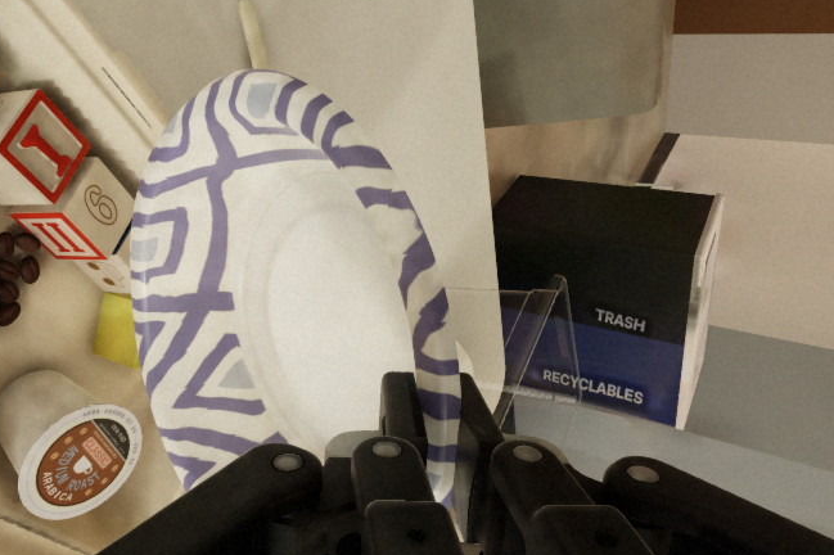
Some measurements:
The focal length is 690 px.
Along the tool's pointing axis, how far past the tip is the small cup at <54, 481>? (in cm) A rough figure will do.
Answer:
9
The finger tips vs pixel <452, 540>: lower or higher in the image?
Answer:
higher
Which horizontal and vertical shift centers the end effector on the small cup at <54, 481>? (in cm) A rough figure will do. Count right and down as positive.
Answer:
-12, +7
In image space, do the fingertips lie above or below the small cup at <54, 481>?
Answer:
above
